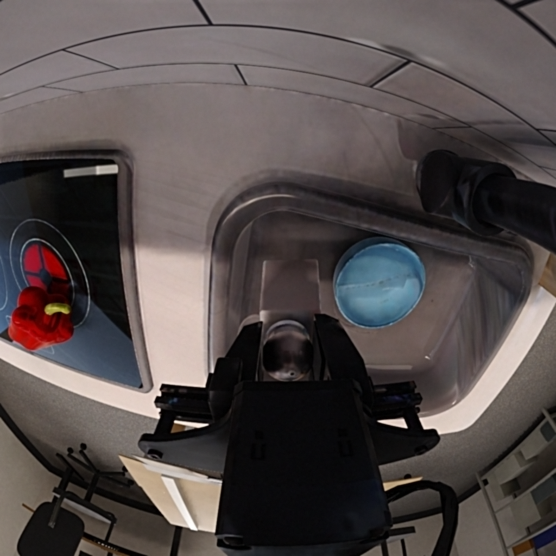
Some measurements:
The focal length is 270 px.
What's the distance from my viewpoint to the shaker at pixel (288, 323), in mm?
About 130 mm
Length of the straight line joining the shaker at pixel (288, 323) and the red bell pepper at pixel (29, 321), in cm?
About 17.7 cm
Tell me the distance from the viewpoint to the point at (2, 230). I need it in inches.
About 5.8 in
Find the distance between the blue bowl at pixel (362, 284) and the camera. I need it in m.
About 0.238 m
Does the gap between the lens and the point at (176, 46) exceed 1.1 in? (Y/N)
Y
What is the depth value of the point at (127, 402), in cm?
About 23.6 cm
